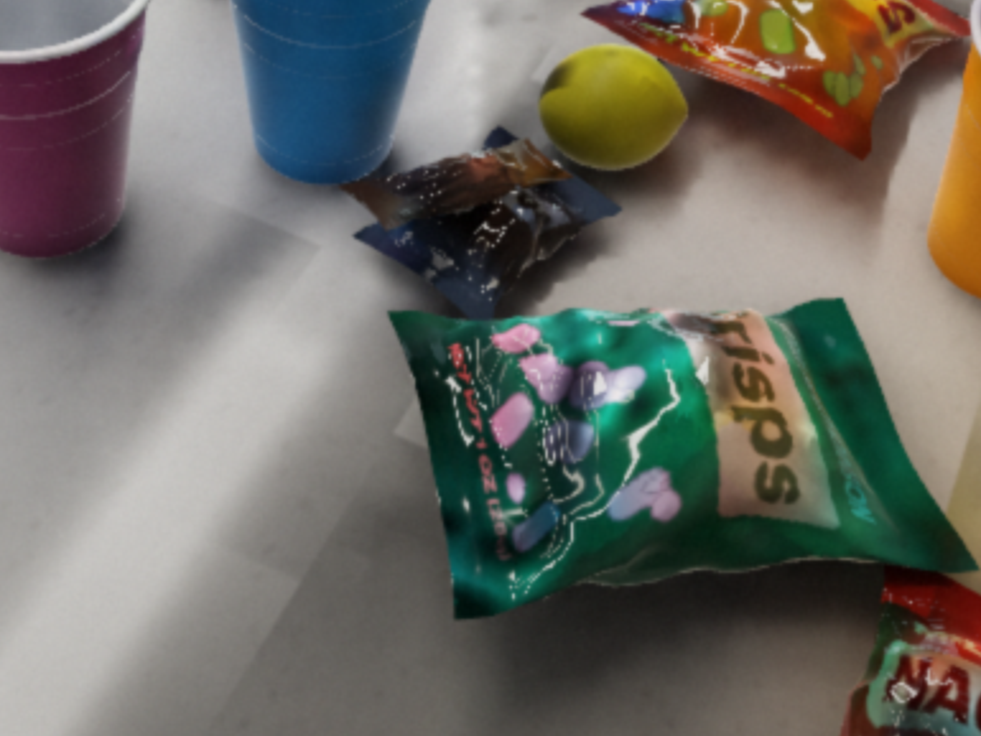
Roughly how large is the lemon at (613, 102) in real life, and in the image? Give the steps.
True span: about 5.4 cm
Edges: (563, 153), (656, 60)
Span in the image = sqrt((656 - 563)^2 + (153 - 60)^2) = 132 px
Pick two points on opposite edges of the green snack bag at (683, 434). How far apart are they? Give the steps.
True span: about 9.1 cm
Edges: (671, 308), (696, 570)
Span in the image = sqrt((696 - 671)^2 + (570 - 308)^2) = 263 px
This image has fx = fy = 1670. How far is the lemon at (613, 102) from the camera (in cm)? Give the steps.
Distance from the camera = focal length * true span / span in the image = 1670 * 5.4 / 132 = 68.3 cm
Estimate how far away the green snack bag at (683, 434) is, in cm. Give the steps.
Distance from the camera = focal length * true span / span in the image = 1670 * 9.1 / 263 = 57.8 cm
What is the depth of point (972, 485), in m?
0.62
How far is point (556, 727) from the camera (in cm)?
52.7
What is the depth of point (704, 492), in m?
0.53
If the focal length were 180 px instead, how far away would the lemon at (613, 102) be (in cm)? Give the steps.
Distance from the camera = focal length * true span / span in the image = 180 * 5.4 / 132 = 7.4 cm
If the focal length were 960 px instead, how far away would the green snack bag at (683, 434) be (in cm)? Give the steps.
Distance from the camera = focal length * true span / span in the image = 960 * 9.1 / 263 = 33.2 cm
